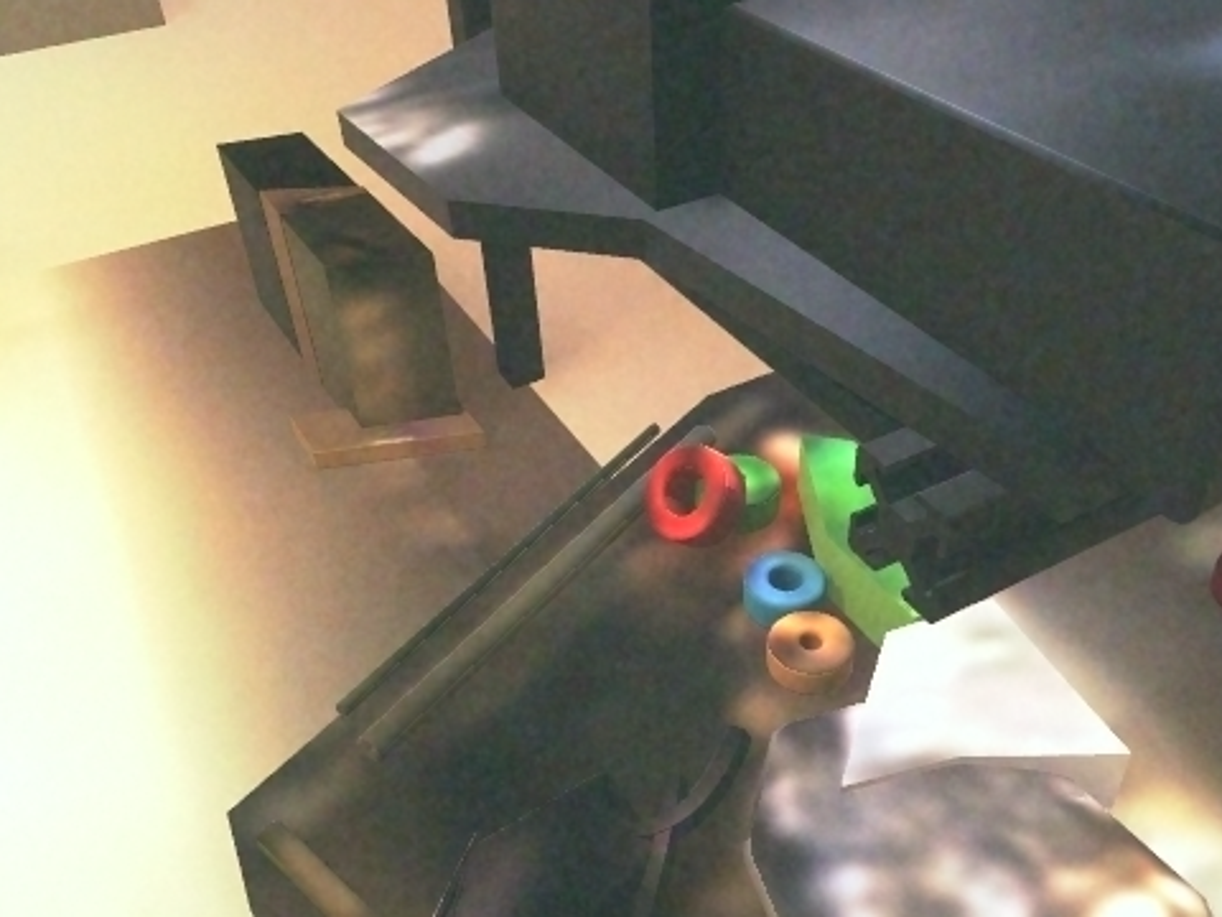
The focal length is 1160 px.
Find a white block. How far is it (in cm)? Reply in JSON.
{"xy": [971, 686], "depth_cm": 33.4}
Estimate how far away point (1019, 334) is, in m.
0.155
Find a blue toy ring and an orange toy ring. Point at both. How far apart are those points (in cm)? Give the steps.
Blue toy ring: at (793, 589), depth ≈ 39.9 cm
Orange toy ring: at (815, 666), depth ≈ 35.9 cm
Gap across the image ≈ 1.9 cm
Depth gap = 39.9 − 35.9 = 4.0 cm
Distance = √(gap across the image² + depth gap²) = √(1.9² + 4.0²) = 4.4 cm
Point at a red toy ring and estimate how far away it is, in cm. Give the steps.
Pixel: (660, 503)
Edge pixels: (649, 473), (740, 519)
Apparent size = √((740 − 649)² + (519 − 473)²) = 102 px
True size ≈ 3.8 cm
Depth = focal length × true size ÷ apparent size = 1160 × 3.8 ÷ 102 = 43.2 cm
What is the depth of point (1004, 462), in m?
0.154
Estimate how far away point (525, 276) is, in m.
1.470
